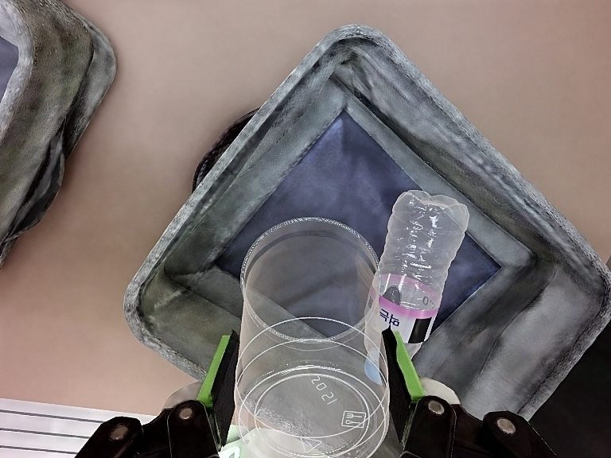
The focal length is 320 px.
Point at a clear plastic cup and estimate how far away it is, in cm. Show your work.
Position in the image: (330, 305)
Opposite edges: (240, 337), (382, 337)
Apparent size = 382 - 240 = 142 px
Actual size ≈ 6.0 cm
Distance = focal length · actual size / apparent size = 320 · 6.0 / 142 = 13.5 cm
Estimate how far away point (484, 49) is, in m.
0.251
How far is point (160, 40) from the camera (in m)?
0.219
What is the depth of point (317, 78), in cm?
18.0
